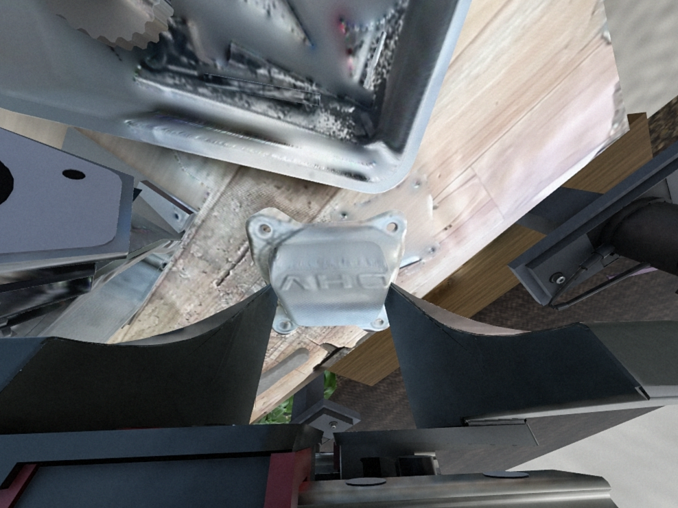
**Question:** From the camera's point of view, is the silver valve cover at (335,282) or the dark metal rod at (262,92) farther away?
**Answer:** dark metal rod

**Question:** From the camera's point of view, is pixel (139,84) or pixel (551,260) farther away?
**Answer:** pixel (551,260)

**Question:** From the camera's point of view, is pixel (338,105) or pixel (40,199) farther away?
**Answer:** pixel (338,105)

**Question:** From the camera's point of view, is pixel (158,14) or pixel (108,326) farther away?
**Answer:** pixel (108,326)

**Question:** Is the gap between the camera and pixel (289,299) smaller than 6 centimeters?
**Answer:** No.

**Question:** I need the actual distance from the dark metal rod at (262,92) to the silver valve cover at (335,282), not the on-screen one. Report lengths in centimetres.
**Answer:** 15.6

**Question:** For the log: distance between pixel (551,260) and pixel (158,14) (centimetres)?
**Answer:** 42.3

